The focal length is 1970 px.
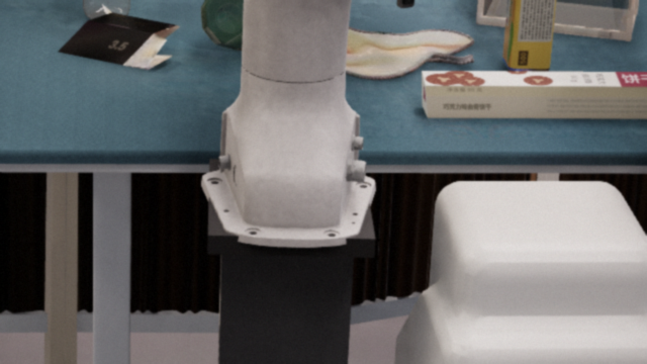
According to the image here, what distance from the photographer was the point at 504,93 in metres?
2.37

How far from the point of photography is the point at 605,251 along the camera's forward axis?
1.98 metres

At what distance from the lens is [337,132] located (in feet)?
6.69

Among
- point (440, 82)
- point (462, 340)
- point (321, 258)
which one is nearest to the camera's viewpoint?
point (462, 340)

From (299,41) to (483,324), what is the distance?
1.120ft

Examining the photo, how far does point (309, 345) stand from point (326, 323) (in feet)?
0.10

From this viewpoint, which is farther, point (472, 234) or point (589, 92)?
point (589, 92)

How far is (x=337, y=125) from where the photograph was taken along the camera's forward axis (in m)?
2.04

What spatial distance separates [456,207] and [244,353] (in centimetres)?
28.2

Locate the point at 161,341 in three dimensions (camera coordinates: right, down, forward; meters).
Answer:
(-0.276, 0.271, 3.353)

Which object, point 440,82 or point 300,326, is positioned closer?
point 300,326

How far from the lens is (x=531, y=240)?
1990 millimetres

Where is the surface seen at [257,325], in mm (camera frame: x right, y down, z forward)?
(-71, 154, 2116)

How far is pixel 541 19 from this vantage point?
8.214 ft

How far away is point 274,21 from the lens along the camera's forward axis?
78.86 inches

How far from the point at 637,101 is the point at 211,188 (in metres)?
0.59

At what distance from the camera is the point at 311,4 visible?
1.99m
